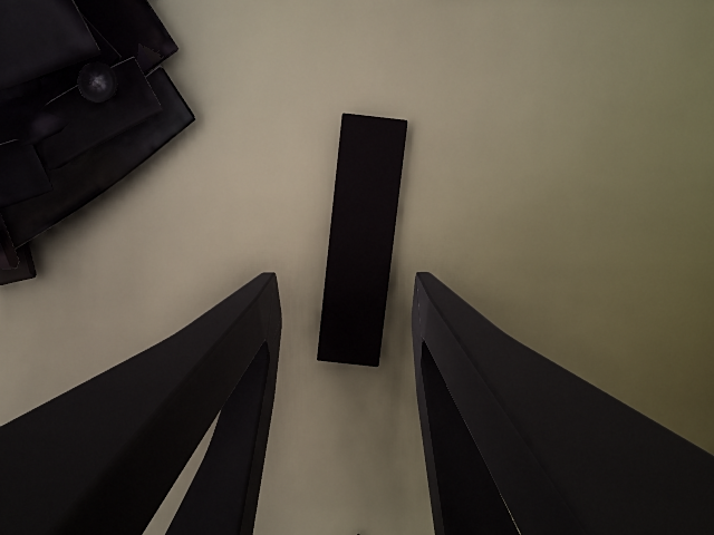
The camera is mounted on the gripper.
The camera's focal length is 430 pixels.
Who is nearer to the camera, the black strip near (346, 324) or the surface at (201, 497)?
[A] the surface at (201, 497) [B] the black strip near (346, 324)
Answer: A
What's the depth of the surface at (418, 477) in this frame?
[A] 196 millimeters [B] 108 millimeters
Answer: B
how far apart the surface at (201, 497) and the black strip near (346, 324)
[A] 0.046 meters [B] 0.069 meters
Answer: A
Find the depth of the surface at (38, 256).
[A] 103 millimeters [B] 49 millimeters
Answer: A
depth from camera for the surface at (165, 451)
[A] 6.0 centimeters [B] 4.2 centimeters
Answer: B
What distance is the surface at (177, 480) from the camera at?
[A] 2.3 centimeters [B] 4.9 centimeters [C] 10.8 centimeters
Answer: C
